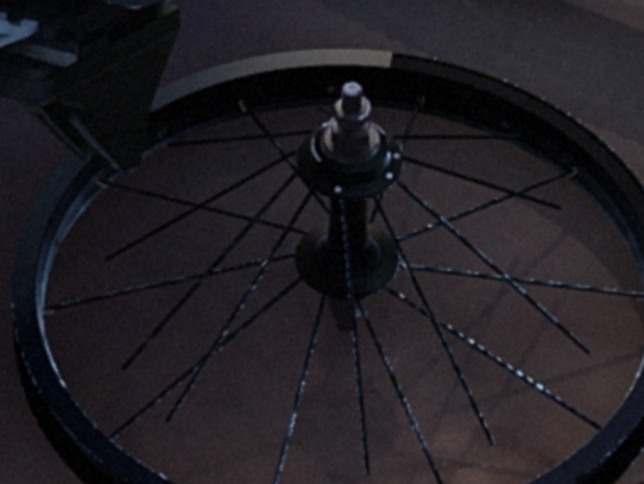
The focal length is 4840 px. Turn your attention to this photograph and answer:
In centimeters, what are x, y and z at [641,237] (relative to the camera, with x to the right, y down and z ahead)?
(14.2, -0.2, 215.9)

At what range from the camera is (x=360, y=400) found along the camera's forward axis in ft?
6.758

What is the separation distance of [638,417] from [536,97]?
197 mm

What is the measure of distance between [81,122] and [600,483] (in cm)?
27.2

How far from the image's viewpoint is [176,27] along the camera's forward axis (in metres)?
2.096

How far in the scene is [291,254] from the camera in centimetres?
212.3

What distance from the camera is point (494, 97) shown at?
2.215m

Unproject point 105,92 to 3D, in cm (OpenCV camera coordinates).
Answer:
(-9.3, -6.4, 207.4)

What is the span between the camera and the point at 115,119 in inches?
82.71

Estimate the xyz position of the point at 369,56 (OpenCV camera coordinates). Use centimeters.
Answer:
(2.2, -8.5, 223.0)

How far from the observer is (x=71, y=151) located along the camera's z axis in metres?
2.137

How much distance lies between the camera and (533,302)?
209.3 cm

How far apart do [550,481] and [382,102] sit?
25.6 cm

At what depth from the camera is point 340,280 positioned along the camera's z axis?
2108 mm

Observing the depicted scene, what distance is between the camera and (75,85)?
2.043 m
